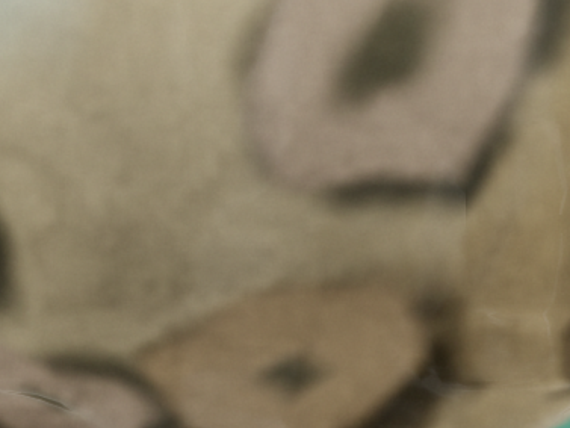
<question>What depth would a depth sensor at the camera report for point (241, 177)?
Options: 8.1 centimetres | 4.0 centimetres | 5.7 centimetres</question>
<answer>8.1 centimetres</answer>
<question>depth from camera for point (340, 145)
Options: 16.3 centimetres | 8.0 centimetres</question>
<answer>8.0 centimetres</answer>
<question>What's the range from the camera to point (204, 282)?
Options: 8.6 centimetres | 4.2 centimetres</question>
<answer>8.6 centimetres</answer>
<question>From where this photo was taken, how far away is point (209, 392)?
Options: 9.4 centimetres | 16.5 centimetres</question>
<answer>9.4 centimetres</answer>
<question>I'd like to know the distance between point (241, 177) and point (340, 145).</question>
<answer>0.7 centimetres</answer>
